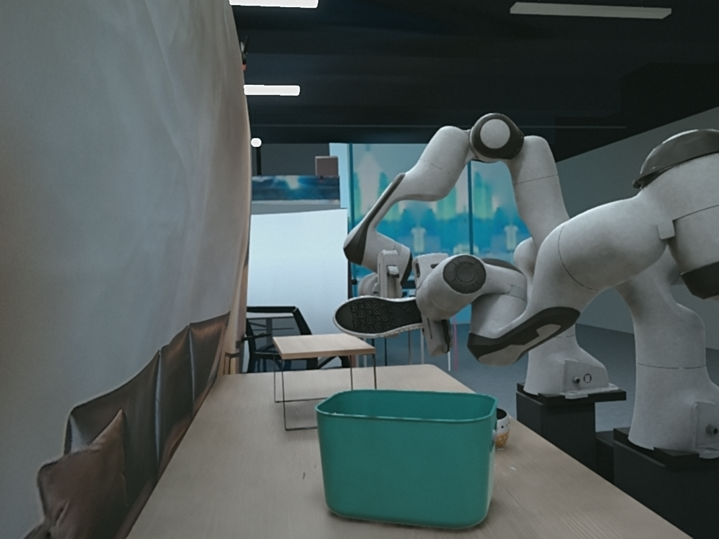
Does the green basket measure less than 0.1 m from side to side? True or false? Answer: false
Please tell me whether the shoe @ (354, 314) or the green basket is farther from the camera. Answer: the shoe
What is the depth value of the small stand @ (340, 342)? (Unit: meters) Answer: 1.40 m
